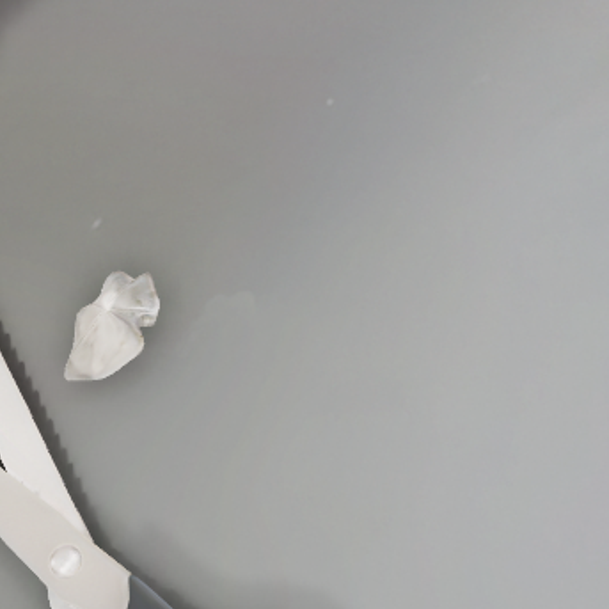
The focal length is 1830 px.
Query: Looking at this photo, what's the depth of the spot at (574, 210)? Report lengths in centimetres. Answer in JSON.
Result: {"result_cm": 48.3}
Query: Looking at this photo, what's the depth of the spot at (403, 306)? Report lengths in centimetres. Answer in JSON.
Result: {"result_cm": 48.1}
Query: Looking at this photo, what's the depth of the spot at (135, 556)? Report lengths in centimetres. Answer in JSON.
Result: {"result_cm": 46.8}
Query: Looking at this photo, what's the depth of the spot at (77, 45)? Report lengths in centimetres. Answer in JSON.
Result: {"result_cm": 53.1}
Query: Looking at this photo, what's the depth of the spot at (206, 13)? Report lengths in centimetres. Answer in JSON.
Result: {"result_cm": 52.7}
Query: Looking at this photo, what's the depth of the spot at (215, 258)? Report lengths in centimetres. Answer in JSON.
Result: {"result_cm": 49.6}
